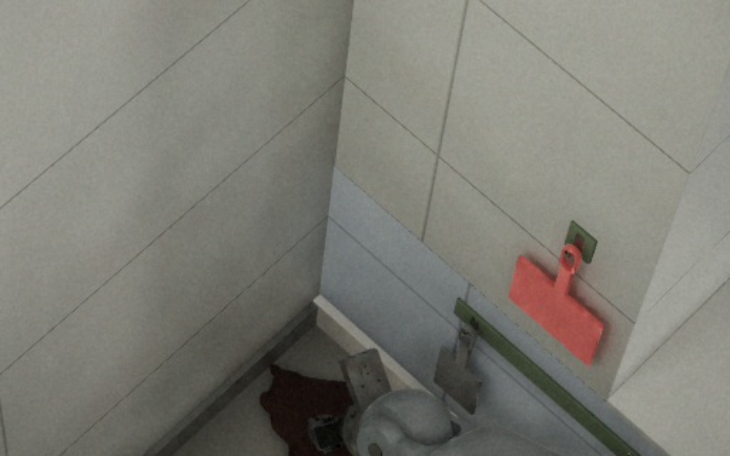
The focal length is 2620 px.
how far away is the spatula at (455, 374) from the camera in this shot around 2.88 meters
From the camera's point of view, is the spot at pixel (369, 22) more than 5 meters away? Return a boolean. false
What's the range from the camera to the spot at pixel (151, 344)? around 2.73 meters
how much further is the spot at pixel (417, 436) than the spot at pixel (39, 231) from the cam around 0.38 meters
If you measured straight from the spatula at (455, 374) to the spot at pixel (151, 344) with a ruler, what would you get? around 0.36 meters
